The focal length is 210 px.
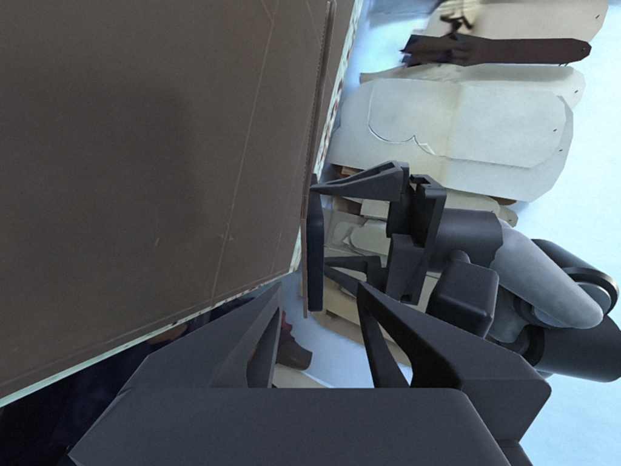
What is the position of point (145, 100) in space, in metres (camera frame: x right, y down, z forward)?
(-0.188, -0.151, 0.238)

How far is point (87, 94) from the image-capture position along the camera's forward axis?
195 millimetres

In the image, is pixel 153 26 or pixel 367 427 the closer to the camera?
pixel 367 427

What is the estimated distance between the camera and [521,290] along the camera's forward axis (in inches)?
5.86

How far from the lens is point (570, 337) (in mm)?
164

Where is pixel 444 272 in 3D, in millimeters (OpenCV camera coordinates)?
(69, 20, 109)

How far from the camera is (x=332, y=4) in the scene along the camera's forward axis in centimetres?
8.4

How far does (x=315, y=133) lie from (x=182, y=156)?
273 millimetres

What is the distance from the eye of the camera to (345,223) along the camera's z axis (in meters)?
1.472

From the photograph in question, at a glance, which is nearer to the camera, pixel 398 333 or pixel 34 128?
pixel 398 333

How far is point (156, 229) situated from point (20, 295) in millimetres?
126

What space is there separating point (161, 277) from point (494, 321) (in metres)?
0.411

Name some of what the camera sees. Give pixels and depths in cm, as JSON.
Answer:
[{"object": "smartphone", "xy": [315, 231], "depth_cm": 12.7}]

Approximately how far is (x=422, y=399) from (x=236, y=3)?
19.04 inches

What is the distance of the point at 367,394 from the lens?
0.040m

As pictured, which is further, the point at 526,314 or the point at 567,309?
the point at 526,314

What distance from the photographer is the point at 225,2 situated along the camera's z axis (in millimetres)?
297

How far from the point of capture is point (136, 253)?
272mm
